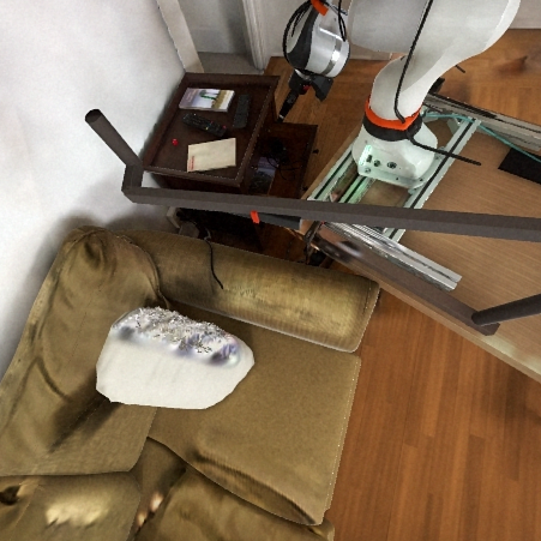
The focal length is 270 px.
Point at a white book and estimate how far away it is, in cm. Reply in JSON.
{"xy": [205, 157], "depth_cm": 102.8}
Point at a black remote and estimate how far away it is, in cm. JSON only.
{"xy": [198, 125], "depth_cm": 106.9}
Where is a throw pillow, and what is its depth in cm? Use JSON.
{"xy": [178, 362], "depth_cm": 69.8}
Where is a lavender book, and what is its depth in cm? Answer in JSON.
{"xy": [194, 98], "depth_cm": 113.9}
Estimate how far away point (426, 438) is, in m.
1.143
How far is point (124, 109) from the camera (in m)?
0.983
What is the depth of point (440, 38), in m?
0.451
